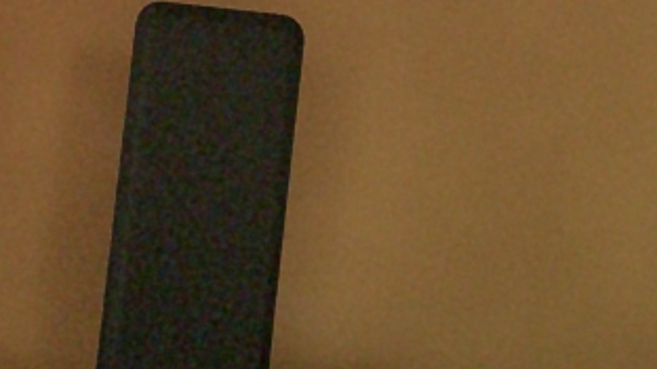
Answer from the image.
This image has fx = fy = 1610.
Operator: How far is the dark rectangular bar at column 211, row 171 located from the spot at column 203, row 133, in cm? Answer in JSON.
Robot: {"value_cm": 0.4}
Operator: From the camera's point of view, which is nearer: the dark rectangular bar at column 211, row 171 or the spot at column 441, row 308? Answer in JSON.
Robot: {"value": "dark rectangular bar at column 211, row 171"}
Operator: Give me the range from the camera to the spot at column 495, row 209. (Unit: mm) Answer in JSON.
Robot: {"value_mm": 245}
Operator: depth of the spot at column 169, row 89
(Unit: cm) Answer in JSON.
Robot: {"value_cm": 18.5}
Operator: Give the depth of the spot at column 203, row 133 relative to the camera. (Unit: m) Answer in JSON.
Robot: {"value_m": 0.185}
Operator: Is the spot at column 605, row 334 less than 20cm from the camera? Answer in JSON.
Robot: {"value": false}
